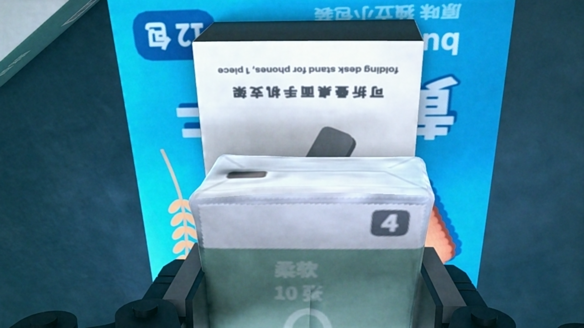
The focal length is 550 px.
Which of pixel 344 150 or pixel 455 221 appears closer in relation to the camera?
pixel 344 150

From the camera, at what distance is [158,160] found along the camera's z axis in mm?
211

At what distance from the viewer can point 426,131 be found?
0.195m

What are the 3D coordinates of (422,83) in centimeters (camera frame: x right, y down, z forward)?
(4.4, -2.7, 18.7)

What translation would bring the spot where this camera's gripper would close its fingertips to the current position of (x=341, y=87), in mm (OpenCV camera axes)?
(9, -56, 11)

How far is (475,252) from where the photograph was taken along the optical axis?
8.42 inches

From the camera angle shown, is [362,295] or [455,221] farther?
[455,221]

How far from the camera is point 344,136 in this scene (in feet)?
0.562

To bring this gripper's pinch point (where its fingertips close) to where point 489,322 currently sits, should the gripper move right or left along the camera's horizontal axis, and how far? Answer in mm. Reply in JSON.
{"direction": "right", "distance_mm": 33}

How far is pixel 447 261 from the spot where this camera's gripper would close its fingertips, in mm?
84

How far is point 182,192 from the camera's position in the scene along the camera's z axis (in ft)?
0.708

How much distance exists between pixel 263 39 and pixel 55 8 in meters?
0.184

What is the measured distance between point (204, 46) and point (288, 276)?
0.074 metres

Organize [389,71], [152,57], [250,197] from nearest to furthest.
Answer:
[250,197] → [389,71] → [152,57]

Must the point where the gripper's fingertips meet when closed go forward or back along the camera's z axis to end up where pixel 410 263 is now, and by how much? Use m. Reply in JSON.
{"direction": "back", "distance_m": 0.025}

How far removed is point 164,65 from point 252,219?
0.298 ft

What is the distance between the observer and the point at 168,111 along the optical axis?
7.93 inches

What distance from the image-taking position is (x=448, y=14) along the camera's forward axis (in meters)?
0.177

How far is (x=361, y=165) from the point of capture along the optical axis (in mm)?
135

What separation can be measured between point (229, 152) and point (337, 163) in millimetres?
51

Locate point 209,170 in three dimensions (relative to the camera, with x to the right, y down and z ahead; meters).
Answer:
(-0.027, 0.002, 0.181)

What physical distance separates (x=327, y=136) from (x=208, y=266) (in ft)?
0.199

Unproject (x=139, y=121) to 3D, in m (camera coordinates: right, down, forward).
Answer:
(-0.056, -0.016, 0.204)

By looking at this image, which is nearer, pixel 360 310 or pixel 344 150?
pixel 360 310

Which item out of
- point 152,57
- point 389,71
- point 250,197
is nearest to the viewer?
point 250,197

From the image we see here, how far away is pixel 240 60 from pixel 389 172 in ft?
0.198

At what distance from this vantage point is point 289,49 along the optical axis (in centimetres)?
16.2
